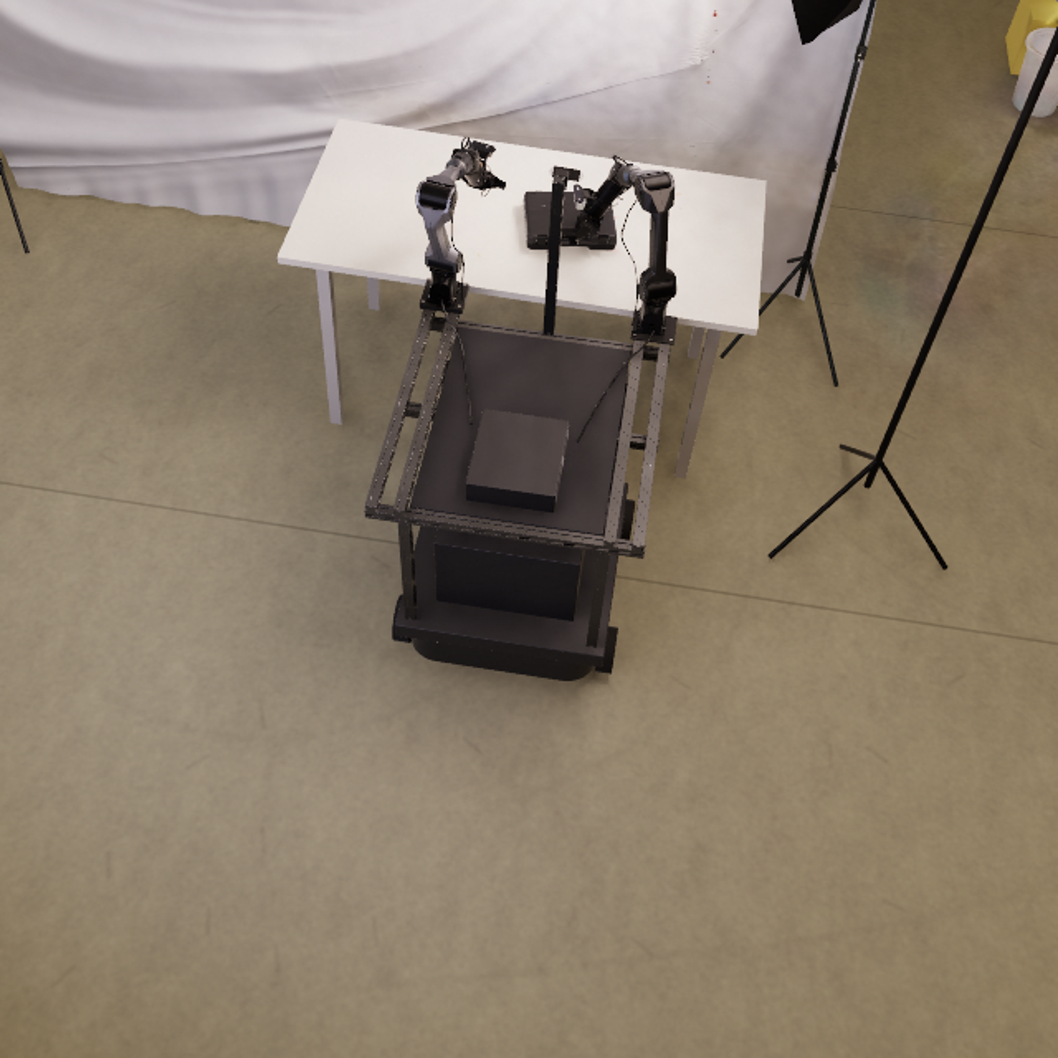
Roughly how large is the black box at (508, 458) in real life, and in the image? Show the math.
Actual size ≈ 23.2 cm
Opposite edges: (472, 453), (562, 467)
Size in the image = √((562 − 472)² + (467 − 453)²) = 91 px
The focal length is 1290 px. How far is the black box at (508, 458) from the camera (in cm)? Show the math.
Depth = focal length × actual size / size in the image = 1290 × 23.2 / 91 = 328.9 cm
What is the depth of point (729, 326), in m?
3.709
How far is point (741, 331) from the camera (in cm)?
371.7
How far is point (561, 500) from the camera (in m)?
3.312
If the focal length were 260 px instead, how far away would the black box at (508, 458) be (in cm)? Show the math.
Depth = focal length × actual size / size in the image = 260 × 23.2 / 91 = 66.3 cm
